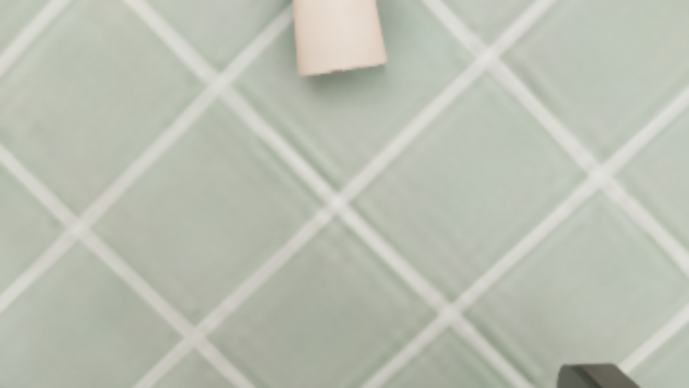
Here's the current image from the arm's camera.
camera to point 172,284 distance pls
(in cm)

It's roughly 21.3 centimetres from the lens.

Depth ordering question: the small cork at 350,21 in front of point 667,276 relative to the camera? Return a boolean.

True

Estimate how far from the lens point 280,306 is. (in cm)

It's about 21.7 centimetres away.

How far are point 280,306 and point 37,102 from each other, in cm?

It comes to 7.6 centimetres.

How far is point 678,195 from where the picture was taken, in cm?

The camera is 22.4 centimetres from point 678,195.

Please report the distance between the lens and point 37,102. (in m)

Roughly 0.202 metres.

